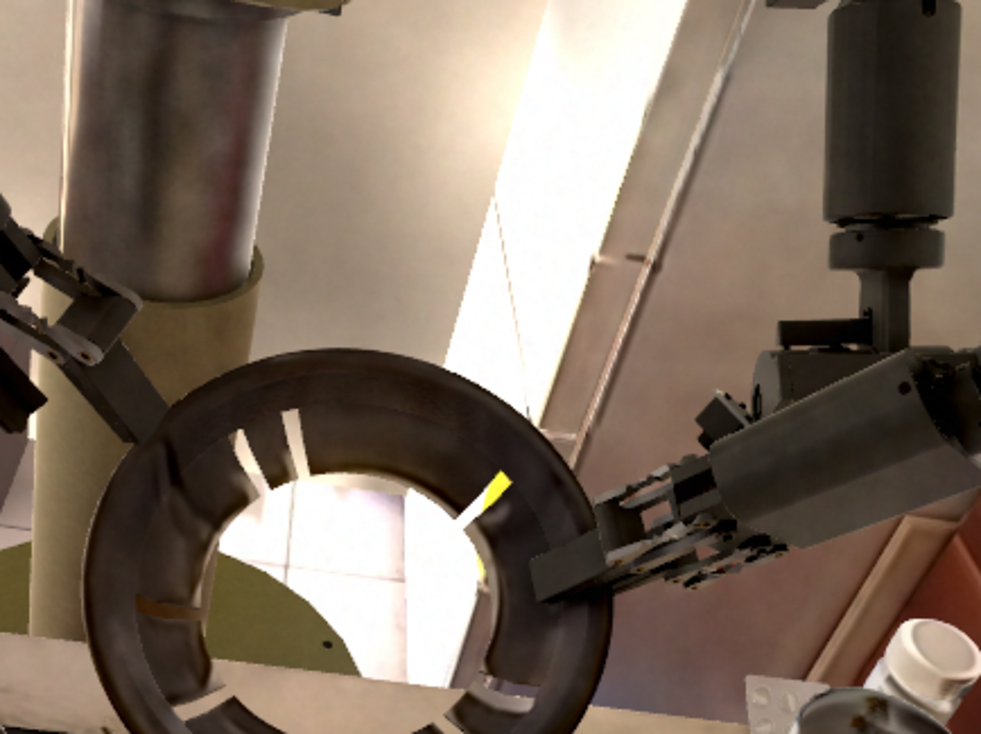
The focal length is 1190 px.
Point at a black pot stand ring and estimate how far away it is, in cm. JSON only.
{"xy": [365, 434], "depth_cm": 65.4}
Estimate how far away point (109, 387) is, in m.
0.49
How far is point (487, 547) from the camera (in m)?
0.64
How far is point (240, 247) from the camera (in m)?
0.83
